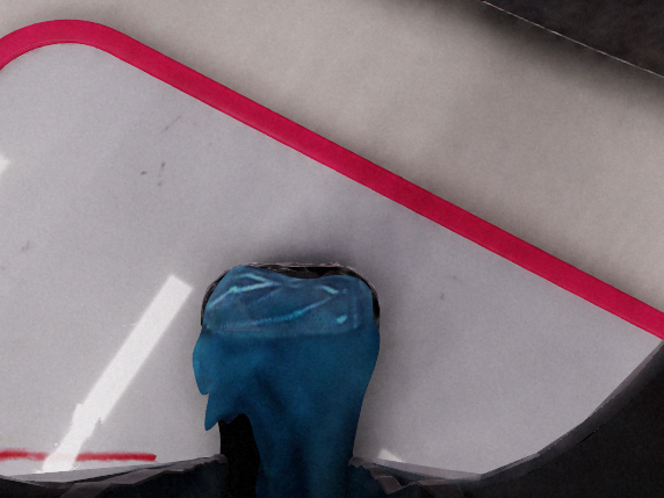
Query: What's the camera depth reading for point [346, 373], in centimeters? A rough figure will do.
Result: approximately 10 cm
Query: Can you tell how far point [505, 239] is from the camera, in centimeters? A rough figure will do.
Result: approximately 13 cm
Query: Range to point [474, 331], in centimeters? A rough figure will do.
Result: approximately 12 cm
Query: Point [496, 222] is how far from the camera, in centimeters? A rough figure will do.
Result: approximately 13 cm
Query: Find the distance between point [550, 1] and the camera. Report lengths in centimeters. A rough figure will do.
Result: approximately 11 cm
